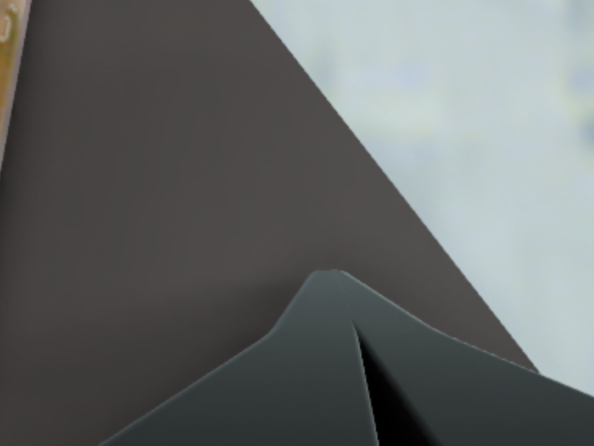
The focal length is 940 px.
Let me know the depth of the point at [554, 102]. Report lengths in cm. 14.0cm
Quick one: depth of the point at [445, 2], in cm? 14.9cm
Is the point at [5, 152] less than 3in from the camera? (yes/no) no
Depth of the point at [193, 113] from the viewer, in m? 0.135m
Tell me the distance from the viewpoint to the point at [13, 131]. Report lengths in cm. 13.4cm
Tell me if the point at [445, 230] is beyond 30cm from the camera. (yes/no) no
